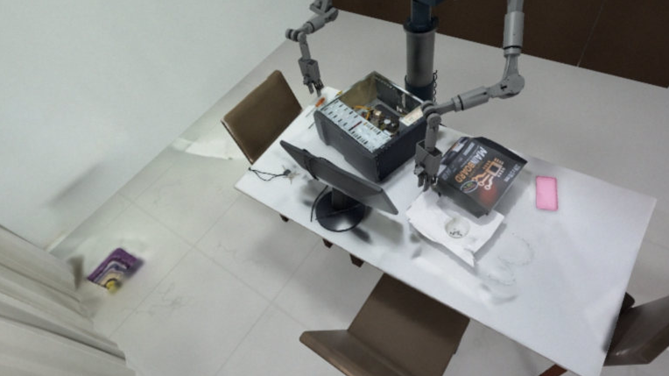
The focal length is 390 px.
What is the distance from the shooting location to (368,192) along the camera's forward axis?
1349 millimetres

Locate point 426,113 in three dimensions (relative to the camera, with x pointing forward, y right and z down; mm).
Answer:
(1316, 312, -251)

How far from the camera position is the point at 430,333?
5.316 ft

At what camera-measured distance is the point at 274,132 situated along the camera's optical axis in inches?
85.23

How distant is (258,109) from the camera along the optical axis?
2062 millimetres

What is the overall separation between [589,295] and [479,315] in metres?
0.379

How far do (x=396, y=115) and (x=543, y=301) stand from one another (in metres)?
1.069

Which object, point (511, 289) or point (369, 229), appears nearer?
point (511, 289)

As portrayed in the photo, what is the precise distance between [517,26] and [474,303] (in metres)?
0.959

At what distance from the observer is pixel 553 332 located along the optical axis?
50.78 inches

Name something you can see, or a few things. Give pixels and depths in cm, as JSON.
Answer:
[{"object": "black printed motherboard carton", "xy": [468, 174], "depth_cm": 156.5}, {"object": "open computer case", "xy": [392, 151], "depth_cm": 166.7}, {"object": "pink phone case", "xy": [545, 183], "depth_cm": 161.7}, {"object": "black monitor", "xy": [331, 213], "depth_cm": 167.6}, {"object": "translucent plastic tub", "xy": [463, 228], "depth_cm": 151.0}]

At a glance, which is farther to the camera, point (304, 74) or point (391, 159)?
point (304, 74)

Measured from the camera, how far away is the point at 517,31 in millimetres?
1303

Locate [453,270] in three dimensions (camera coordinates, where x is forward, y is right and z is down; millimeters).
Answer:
(1466, 447, 309)

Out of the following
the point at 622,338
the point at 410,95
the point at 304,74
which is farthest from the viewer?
the point at 304,74

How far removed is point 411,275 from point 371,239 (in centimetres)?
21.7

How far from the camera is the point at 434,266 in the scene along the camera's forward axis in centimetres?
148.6

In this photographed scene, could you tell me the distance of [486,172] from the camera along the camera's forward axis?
1.565m
